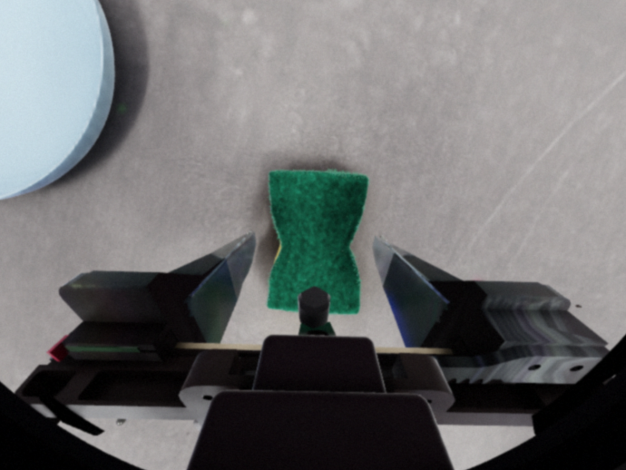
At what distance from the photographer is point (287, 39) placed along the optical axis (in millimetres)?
155

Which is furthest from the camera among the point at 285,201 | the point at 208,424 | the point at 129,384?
the point at 285,201

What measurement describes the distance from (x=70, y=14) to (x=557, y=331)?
319mm

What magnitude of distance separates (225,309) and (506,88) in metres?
0.253

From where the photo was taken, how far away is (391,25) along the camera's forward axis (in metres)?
0.155

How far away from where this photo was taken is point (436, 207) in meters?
0.162

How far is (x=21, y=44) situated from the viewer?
0.491 ft

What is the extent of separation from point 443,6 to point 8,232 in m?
0.378

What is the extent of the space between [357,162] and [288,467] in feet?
0.540

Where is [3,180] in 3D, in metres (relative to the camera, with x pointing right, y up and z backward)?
(-0.230, 0.041, -0.153)

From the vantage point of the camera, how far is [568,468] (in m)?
0.009

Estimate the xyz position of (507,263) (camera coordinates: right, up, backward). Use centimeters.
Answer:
(16.0, -2.3, -16.4)

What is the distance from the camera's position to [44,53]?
15.0 cm

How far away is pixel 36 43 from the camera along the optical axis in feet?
0.491

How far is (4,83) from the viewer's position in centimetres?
15.1

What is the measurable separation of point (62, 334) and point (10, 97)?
183 millimetres

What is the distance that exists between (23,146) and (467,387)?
0.994 ft

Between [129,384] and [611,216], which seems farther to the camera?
[611,216]

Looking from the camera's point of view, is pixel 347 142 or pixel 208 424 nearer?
pixel 208 424

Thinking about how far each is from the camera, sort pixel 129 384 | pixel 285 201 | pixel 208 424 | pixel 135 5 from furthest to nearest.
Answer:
pixel 135 5 > pixel 285 201 > pixel 129 384 > pixel 208 424

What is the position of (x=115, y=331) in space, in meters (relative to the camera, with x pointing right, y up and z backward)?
(-0.063, -0.031, -0.065)

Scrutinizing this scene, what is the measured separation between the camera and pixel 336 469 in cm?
2.4

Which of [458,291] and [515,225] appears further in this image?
[515,225]
